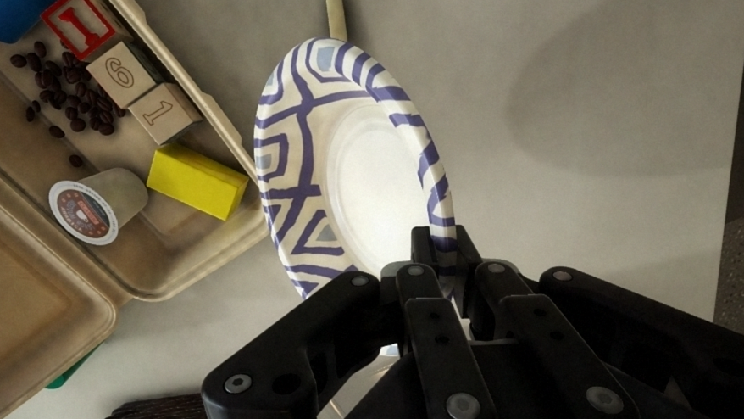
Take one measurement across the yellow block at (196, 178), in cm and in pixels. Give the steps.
Actual span ≈ 4.1 cm
Edges: (186, 203), (206, 156)
Apparent span = √((206 - 186)² + (203 - 156)²) = 51 px
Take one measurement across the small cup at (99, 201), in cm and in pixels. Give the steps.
Actual span ≈ 4.9 cm
Edges: (93, 175), (109, 243)
Apparent span = √((109 - 93)² + (243 - 175)²) = 70 px
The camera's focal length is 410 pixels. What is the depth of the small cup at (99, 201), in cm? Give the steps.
Depth = focal length × actual span / apparent span = 410 × 4.9 / 70 = 28.7 cm
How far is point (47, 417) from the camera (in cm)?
44.3
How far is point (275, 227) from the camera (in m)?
0.249
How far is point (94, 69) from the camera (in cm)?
26.1
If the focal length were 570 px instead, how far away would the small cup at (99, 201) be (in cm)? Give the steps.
Depth = focal length × actual span / apparent span = 570 × 4.9 / 70 = 39.9 cm
